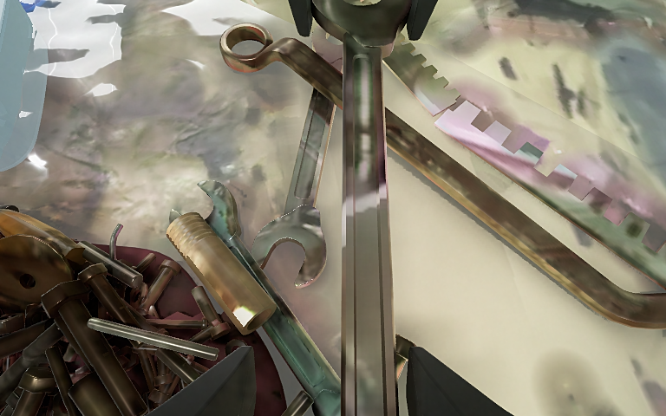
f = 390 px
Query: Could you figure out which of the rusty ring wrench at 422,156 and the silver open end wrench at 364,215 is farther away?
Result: The rusty ring wrench
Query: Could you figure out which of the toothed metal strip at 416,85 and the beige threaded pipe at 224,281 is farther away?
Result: The toothed metal strip
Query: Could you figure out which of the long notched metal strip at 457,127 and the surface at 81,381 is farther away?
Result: The long notched metal strip at 457,127
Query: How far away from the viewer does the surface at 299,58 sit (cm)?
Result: Roughly 19.6 cm
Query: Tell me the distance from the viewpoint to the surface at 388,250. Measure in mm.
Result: Roughly 93 mm
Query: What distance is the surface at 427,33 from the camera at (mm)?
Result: Roughly 234 mm
